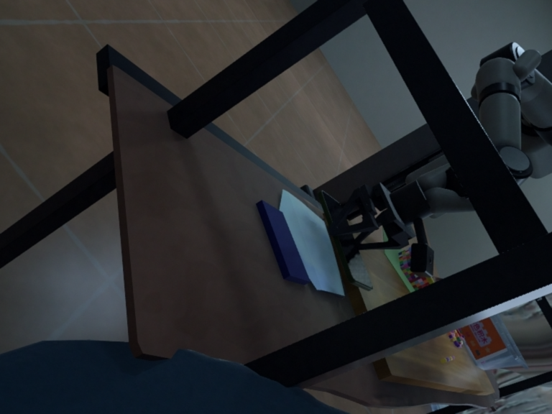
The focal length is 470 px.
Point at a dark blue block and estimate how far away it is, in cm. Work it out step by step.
Location: (284, 259)
Opposite edges: (265, 201), (298, 283)
Size in pixels = √((298 − 265)² + (283 − 201)²) = 88 px
Real size ≈ 12.0 cm
Distance = focal length × real size ÷ size in pixels = 470 × 12.0 ÷ 88 = 64.1 cm
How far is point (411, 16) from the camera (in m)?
0.42
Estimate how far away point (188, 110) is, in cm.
54.5
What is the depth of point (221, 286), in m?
0.47
